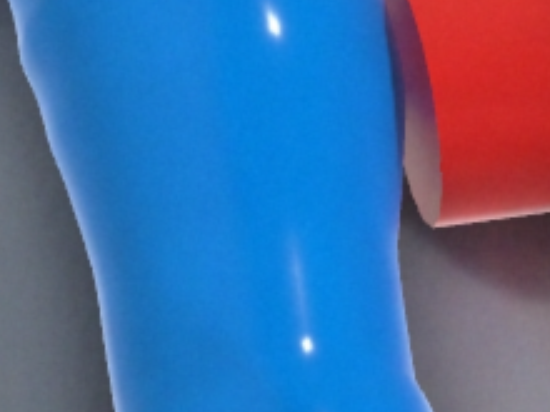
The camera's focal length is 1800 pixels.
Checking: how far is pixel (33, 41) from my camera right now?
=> approx. 131mm
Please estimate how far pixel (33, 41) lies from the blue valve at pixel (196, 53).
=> approx. 15mm
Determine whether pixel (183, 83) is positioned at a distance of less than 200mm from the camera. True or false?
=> true
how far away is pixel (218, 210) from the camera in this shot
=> approx. 121mm
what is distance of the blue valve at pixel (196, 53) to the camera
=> approx. 123mm
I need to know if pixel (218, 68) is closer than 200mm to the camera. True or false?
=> true
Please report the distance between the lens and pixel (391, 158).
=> approx. 129mm
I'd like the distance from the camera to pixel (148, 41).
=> approx. 124mm
